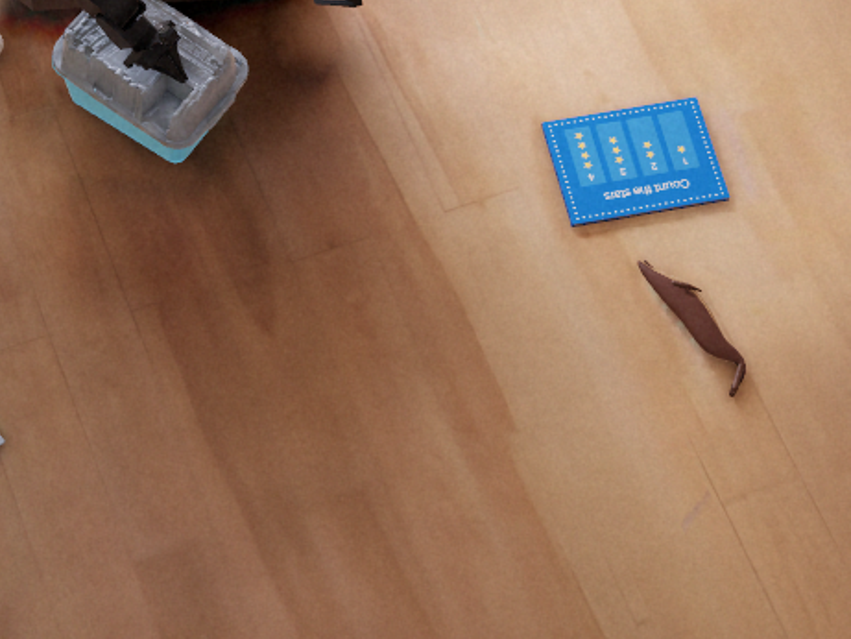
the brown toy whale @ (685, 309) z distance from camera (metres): 4.32
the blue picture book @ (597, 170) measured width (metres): 0.31
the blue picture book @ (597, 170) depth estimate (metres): 4.47
